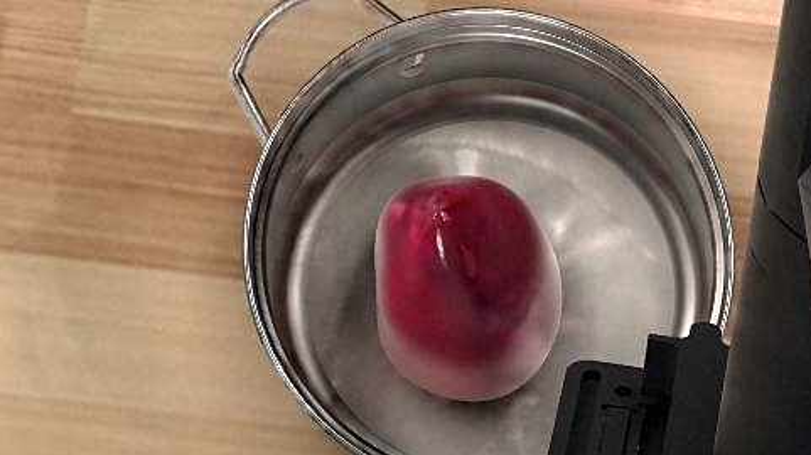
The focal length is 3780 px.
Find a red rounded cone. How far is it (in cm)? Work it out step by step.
Position in the image: (496, 277)
Edges: (376, 288), (561, 288)
Size in the image = 561 - 376 = 185 px
Real size ~ 3.8 cm
Depth = focal length * real size / size in the image = 3780 * 3.8 / 185 = 77.6 cm
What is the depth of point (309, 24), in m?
0.786
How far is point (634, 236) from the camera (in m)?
0.772
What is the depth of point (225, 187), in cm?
77.7
